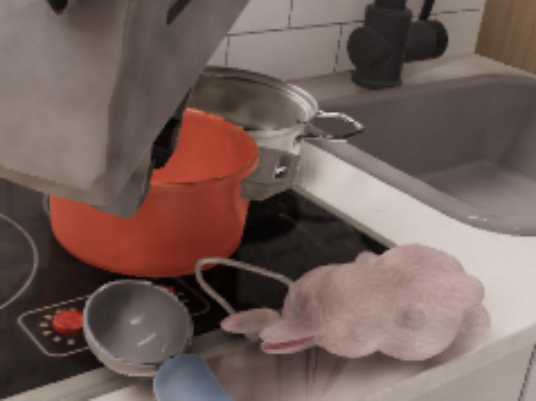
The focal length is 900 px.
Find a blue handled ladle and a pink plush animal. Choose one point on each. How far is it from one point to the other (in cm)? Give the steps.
Blue handled ladle: pixel (120, 334), depth ≈ 30.0 cm
Pink plush animal: pixel (404, 321), depth ≈ 30.4 cm
Gap across the image ≈ 9.6 cm
Depth gap = 30.4 - 30.0 = 0.4 cm
Straight-line distance = sqrt(gap across the image^2 + depth gap^2) = sqrt(9.6^2 + 0.4^2) = 9.6 cm
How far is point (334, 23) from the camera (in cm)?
60.6
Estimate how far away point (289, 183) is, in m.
0.339
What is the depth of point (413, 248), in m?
0.326
